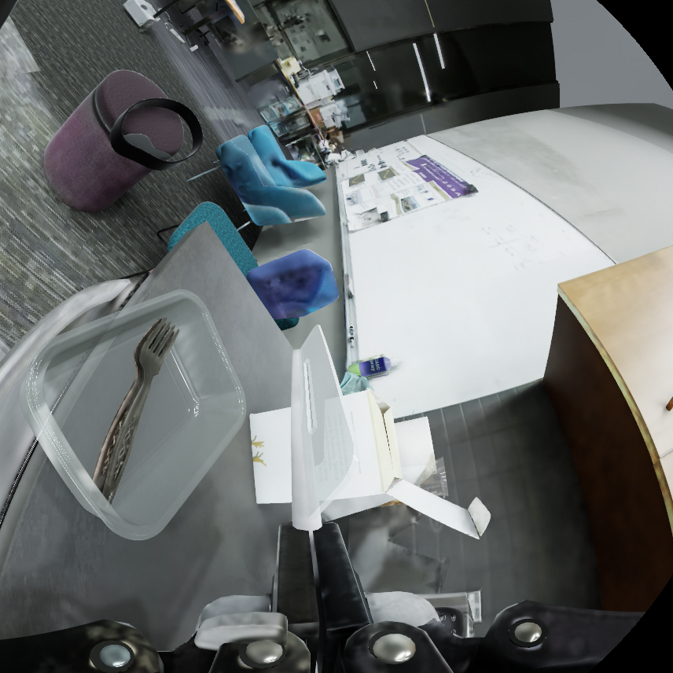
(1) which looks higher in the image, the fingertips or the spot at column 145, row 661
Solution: the fingertips
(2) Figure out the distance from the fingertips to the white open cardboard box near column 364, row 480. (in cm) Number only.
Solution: 25.6
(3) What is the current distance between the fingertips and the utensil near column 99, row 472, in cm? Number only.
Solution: 17.7
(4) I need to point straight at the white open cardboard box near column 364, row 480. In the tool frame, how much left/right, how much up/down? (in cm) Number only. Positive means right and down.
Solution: [6.9, 7.8]
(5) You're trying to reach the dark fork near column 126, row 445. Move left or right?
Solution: left
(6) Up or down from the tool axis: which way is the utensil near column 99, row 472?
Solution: down
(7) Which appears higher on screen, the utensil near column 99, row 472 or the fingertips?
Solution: the utensil near column 99, row 472
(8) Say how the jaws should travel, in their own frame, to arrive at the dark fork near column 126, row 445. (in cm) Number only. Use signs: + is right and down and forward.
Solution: [-12.7, 1.5, 12.8]
